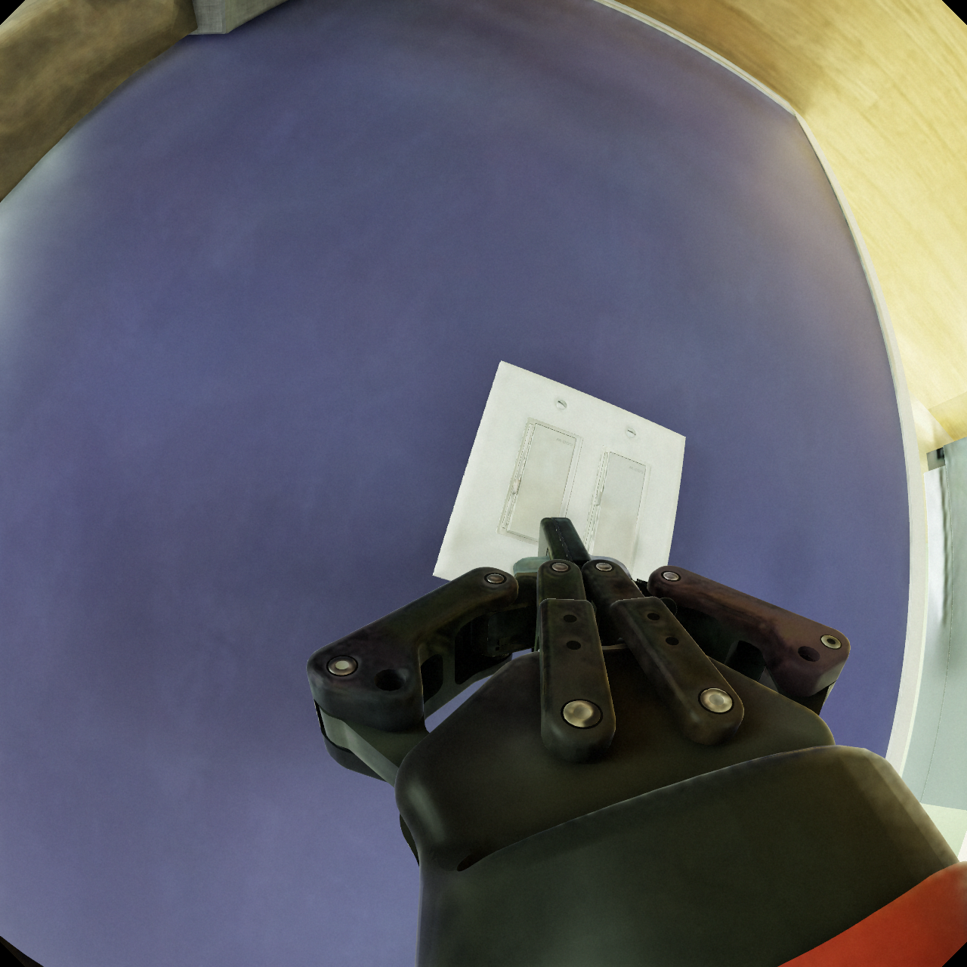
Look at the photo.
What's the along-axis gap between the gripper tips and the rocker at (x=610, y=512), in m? 0.073 metres
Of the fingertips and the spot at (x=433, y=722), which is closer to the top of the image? The fingertips
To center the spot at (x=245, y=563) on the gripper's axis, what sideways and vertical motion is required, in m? Left 0.139 metres; down 0.026 metres
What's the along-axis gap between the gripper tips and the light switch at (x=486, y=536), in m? 0.055 metres
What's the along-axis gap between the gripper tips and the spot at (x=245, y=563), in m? 0.027 metres
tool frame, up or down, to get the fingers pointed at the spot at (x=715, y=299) Up
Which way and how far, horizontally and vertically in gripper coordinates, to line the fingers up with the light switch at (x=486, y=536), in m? Left 0.023 metres; down 0.023 metres
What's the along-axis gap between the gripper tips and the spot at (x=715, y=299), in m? 0.206 metres
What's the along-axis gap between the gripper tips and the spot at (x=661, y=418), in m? 0.125 metres
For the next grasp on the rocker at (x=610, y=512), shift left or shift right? Right
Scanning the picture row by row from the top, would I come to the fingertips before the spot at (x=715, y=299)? No
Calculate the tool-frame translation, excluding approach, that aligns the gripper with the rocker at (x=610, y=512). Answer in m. Right 0.045 metres; down 0.019 metres
